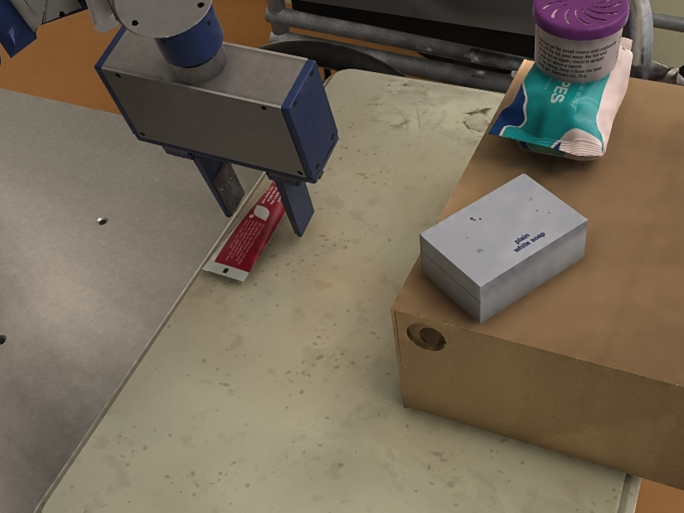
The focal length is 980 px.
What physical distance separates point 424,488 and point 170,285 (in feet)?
1.434

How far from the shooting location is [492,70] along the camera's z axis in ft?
5.752

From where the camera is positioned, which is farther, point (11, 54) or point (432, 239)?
point (432, 239)

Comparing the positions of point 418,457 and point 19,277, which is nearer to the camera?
point 418,457

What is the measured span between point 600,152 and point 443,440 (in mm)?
219

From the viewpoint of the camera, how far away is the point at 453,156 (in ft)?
2.851

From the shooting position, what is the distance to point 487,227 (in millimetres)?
604

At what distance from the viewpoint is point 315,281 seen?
779 millimetres

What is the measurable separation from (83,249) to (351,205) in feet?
1.154

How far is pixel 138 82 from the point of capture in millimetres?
675

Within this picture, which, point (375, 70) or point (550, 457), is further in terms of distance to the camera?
point (375, 70)

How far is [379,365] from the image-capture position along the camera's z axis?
714mm

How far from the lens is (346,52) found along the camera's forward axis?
1179 millimetres

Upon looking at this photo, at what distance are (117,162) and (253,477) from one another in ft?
1.914

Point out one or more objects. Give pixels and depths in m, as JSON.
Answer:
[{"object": "purple lidded air freshener tub", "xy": [601, 61], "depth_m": 0.650}, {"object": "small carton", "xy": [543, 229], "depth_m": 0.598}]

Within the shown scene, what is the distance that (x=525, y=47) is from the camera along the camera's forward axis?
1.142m

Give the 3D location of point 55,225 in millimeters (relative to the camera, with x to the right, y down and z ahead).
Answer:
(-312, -34, 1075)

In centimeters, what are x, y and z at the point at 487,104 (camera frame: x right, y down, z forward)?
(13.6, -14.3, 91.7)
